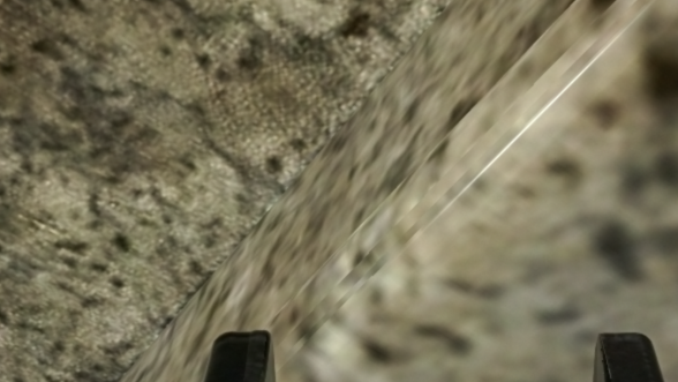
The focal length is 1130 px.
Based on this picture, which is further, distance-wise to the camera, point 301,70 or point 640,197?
point 301,70

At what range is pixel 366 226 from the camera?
0.794 ft

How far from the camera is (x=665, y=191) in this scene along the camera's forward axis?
0.216 meters

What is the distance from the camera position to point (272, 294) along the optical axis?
0.318 metres

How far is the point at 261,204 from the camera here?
369 millimetres

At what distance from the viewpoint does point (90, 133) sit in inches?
14.07

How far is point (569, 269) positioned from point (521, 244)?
12mm

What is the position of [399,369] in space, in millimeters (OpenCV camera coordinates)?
(13, 40, 249)

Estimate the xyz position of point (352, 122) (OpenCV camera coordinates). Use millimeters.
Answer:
(4, -21, 342)

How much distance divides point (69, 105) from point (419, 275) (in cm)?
16.1

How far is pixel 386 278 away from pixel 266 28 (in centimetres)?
12.1

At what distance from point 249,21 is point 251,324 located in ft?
0.288

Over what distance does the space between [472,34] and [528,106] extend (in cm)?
8.4

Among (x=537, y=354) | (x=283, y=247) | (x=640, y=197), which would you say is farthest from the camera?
(x=283, y=247)

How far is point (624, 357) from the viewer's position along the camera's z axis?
136mm

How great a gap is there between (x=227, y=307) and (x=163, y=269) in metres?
0.047

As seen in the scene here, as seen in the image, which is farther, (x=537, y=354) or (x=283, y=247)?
(x=283, y=247)

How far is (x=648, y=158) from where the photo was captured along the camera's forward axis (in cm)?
21.2

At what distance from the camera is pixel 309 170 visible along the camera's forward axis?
1.162 feet

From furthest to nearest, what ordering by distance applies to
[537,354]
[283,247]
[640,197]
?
1. [283,247]
2. [537,354]
3. [640,197]

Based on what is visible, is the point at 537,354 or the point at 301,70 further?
the point at 301,70

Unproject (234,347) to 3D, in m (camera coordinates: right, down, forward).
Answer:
(-0.013, 0.020, 0.142)

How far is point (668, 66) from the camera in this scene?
0.657 ft
